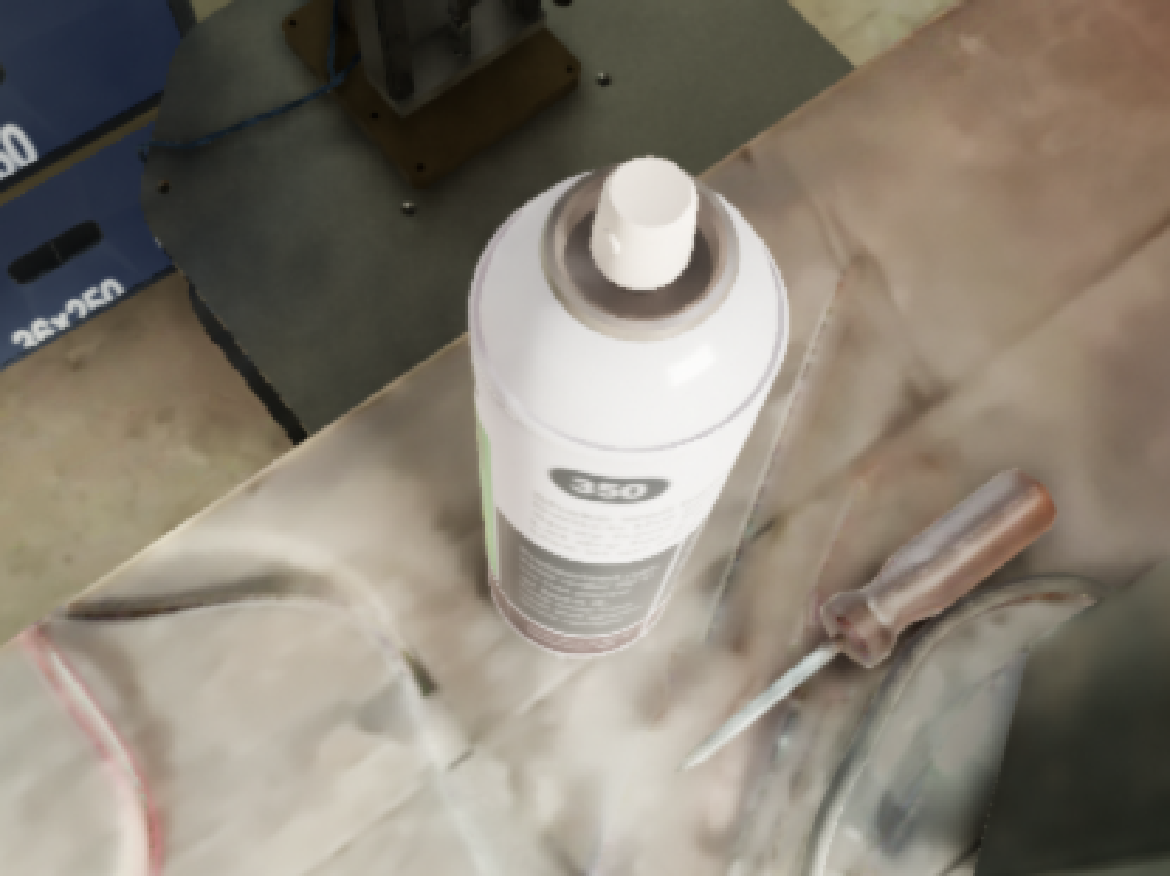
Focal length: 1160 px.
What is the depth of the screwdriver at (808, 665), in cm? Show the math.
True span ≈ 13.4 cm
Endpoints: (676, 770), (1043, 482)
Span in the image = √((1043 − 676)² + (770 − 482)²) = 467 px
Distance from the camera = focal length × true span ÷ span in the image = 1160 × 13.4 ÷ 467 = 33.3 cm
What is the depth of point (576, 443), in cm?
19.2
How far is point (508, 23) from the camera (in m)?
0.889
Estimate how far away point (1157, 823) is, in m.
0.228
